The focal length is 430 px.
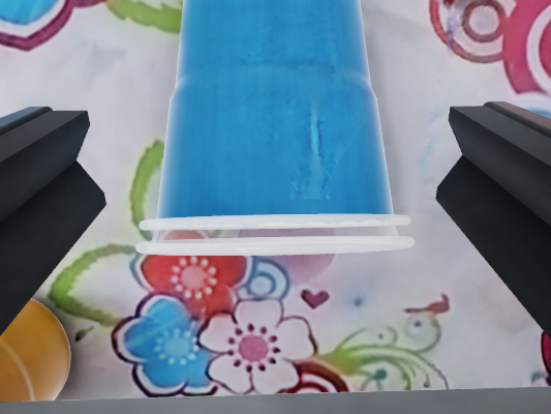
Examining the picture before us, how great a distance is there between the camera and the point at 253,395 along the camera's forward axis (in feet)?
0.077

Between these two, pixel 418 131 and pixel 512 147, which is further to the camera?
pixel 418 131

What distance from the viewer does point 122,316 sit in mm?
170

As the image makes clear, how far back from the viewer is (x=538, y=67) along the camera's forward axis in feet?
0.521

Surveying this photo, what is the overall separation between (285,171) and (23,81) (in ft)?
0.393

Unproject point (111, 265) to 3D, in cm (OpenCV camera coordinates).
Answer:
(-6.3, 2.2, 16.8)

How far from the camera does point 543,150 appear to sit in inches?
2.48

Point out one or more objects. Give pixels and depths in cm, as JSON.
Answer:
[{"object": "blue plastic cup", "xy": [302, 72], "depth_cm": 10.0}]

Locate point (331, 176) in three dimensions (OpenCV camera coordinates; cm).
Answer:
(1.3, -0.7, 9.8)

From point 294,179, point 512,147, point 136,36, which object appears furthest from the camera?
point 136,36

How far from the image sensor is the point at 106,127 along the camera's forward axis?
0.530 ft

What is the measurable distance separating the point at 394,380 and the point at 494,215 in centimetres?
12.0

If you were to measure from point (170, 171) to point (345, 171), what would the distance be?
0.044 meters

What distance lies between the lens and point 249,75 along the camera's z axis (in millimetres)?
100

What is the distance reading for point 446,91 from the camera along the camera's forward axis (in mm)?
160

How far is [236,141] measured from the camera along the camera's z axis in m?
0.098

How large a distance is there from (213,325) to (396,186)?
0.090 m

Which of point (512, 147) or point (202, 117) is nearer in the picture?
point (512, 147)
